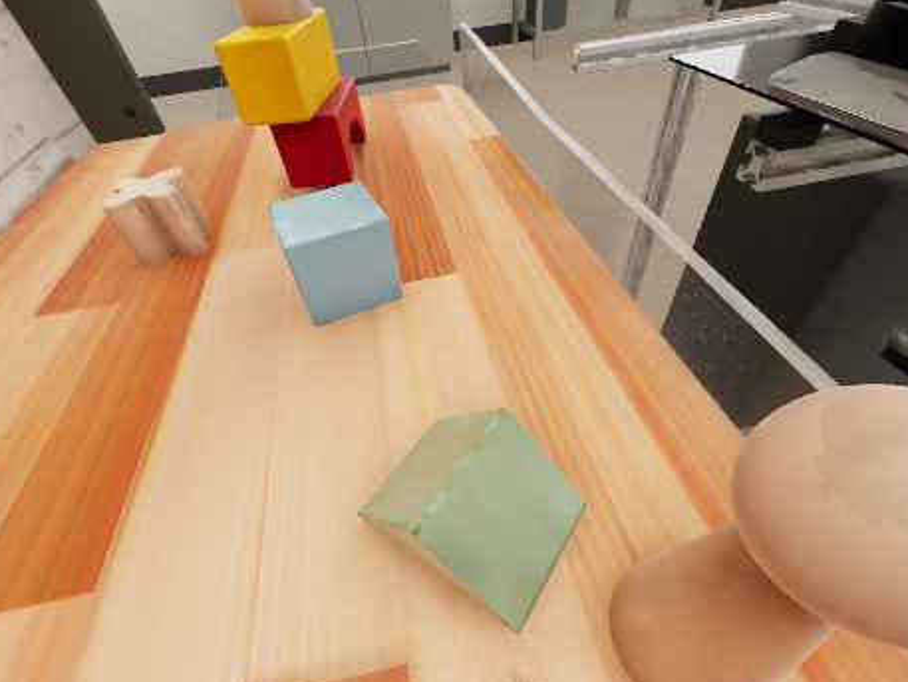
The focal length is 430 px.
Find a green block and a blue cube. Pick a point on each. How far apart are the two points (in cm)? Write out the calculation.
Green block: pixel (448, 490), depth ≈ 7.3 cm
Blue cube: pixel (320, 245), depth ≈ 11.7 cm
Difference in the image plane ≈ 6.6 cm
Depth difference = 11.7 - 7.3 = 4.4 cm
Total distance = sqrt(difference in the image plane^2 + depth difference^2) = sqrt(6.6^2 + 4.4^2) = 7.9 cm
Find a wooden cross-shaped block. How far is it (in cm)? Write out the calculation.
Position in the image: (157, 229)
Edge pixels: (123, 237), (197, 197)
Apparent size = sqrt((197 - 123)^2 + (237 - 197)^2) = 84 px
Physical size ≈ 3.2 cm
Distance = focal length * physical size / apparent size = 430 * 3.2 / 84 = 16.4 cm
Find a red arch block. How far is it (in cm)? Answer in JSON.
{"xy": [304, 150], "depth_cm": 19.0}
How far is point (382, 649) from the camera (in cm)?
7.5
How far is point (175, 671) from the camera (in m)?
0.07
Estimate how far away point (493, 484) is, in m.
0.08
